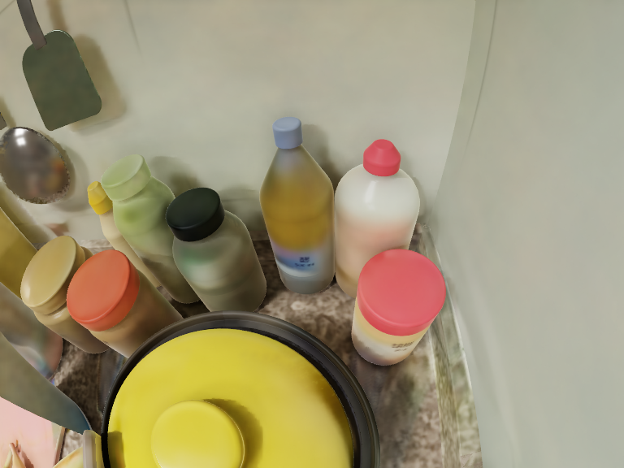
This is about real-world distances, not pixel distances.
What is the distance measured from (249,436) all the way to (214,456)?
27mm

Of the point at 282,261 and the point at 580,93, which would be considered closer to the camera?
the point at 580,93

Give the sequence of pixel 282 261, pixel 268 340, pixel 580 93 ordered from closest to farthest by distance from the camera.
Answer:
pixel 580 93 < pixel 268 340 < pixel 282 261

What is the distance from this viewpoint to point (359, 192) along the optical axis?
0.779 ft

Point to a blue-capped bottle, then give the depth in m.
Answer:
(299, 225), 0.252 m

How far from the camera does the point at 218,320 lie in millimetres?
232

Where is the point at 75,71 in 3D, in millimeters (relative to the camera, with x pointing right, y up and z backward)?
(-206, 142, -169)

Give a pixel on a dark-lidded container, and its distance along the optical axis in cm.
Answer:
(224,242), 25.7 cm

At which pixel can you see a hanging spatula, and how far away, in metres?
[49,77], 0.166 metres

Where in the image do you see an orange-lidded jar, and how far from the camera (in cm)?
(110, 311), 20.0 cm

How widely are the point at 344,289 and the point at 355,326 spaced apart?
0.257 ft

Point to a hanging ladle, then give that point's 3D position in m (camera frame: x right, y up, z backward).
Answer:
(29, 169), at (-0.335, 0.077, -0.228)

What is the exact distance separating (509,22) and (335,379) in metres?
0.283

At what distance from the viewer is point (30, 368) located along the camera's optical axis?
0.193m

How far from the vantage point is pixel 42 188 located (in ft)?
0.832

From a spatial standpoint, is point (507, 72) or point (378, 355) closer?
point (507, 72)

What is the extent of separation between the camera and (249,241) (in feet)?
0.943

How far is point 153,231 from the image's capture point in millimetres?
249

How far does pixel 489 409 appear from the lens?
0.594ft

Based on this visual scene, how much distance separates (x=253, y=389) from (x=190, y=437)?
5.4cm

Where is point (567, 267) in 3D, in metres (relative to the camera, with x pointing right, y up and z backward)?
(0.137, -0.018, -0.115)

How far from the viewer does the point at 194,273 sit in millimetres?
256
